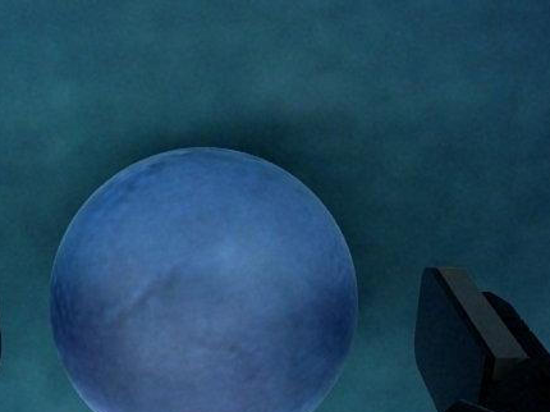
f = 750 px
* **side offset from the fingertips to the point at <525, 59> (centimeters; count left as positive):** -7.0
* **jaw alignment to the point at <392, 146> (centimeters; positive means left and down):** (-4.2, -2.5)
* **wrist-cam vertical offset from the tool axis to the point at <525, 59> (centimeters; use signs: + is down):** -4.4
* **fingertip-to-point at <490, 248> lateral offset (centimeters; positive means left):** -6.9
